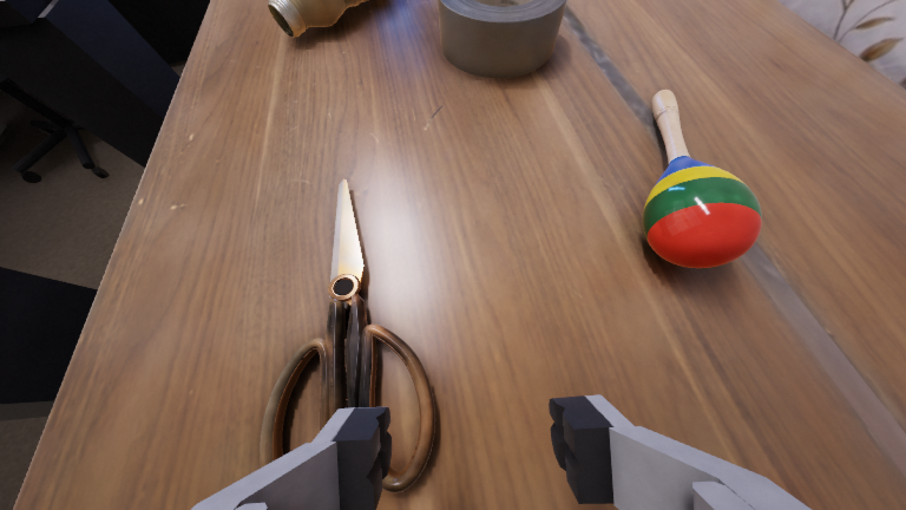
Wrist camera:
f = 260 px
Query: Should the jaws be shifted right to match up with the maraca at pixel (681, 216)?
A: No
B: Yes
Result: B
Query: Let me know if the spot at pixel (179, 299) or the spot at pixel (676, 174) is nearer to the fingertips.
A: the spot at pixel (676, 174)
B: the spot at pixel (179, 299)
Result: A
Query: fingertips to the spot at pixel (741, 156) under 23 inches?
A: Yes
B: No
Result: A
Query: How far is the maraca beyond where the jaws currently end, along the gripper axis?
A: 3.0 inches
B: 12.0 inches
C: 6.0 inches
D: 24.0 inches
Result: A
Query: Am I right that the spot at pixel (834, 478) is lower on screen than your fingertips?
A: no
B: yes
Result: B
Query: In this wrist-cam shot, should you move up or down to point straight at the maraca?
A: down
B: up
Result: B
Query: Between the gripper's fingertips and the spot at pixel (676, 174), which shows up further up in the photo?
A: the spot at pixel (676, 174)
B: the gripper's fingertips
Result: A
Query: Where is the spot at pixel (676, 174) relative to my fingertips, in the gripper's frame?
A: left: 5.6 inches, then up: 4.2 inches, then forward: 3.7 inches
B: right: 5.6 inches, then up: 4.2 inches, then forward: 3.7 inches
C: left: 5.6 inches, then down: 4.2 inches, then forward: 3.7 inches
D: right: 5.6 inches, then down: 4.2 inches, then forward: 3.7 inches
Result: B
